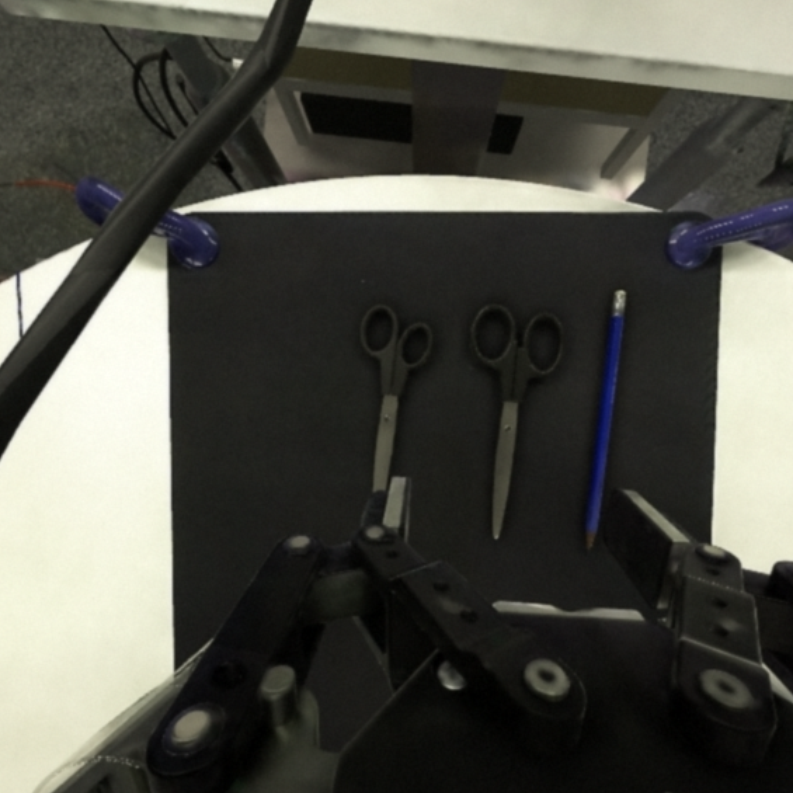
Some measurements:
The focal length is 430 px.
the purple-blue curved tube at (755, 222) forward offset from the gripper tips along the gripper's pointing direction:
6 inches.
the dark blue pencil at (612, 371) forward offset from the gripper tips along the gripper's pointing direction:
5 inches.
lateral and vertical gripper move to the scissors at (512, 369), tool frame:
1 inch right / 1 inch up.
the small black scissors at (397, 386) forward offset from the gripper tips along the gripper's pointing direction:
5 inches.
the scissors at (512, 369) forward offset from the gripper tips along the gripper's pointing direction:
5 inches.
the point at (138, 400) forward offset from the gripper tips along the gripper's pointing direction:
5 inches.
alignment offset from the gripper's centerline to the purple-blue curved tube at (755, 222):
7 inches right / 5 inches up.
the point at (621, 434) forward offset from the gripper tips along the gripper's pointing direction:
5 inches.
